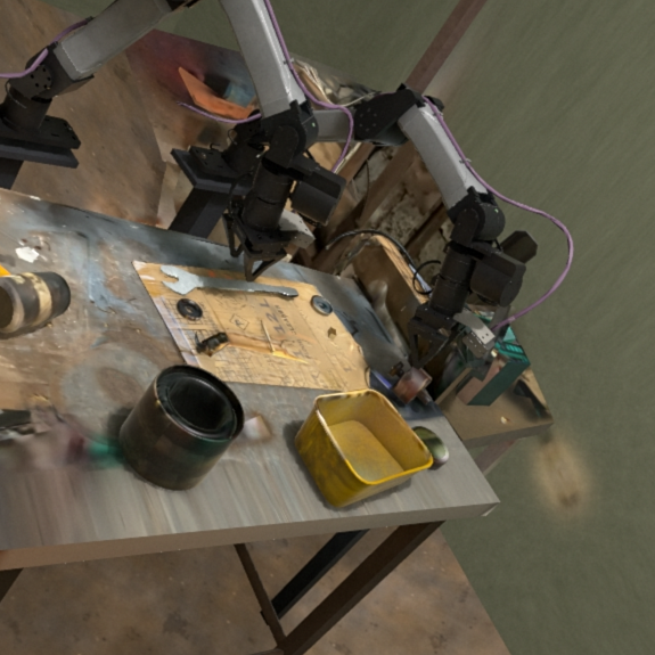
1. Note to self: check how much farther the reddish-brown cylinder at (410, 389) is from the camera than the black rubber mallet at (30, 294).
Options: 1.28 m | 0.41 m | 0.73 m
0.41 m
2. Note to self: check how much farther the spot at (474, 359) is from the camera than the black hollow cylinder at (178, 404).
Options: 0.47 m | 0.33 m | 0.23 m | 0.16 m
0.47 m
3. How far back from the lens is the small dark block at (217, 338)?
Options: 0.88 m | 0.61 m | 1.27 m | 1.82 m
1.27 m
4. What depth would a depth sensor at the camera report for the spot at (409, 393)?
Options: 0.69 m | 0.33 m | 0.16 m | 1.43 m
1.43 m
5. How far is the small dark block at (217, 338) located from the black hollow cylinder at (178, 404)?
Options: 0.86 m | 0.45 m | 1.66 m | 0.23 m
0.23 m
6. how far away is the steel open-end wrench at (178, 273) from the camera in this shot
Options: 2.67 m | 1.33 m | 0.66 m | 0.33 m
1.33 m
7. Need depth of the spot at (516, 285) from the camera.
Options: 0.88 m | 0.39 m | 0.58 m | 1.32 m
1.32 m
